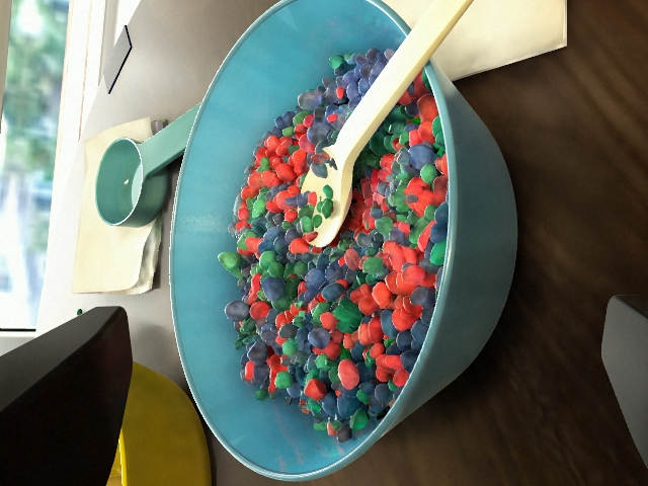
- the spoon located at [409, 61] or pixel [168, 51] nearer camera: the spoon located at [409, 61]
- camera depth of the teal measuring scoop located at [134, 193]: 20.8 inches
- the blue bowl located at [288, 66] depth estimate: 12.4 inches
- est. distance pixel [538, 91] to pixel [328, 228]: 3.7 inches
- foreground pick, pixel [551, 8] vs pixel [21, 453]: pixel [21, 453]
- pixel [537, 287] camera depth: 10.3 inches
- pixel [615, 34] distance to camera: 9.7 inches
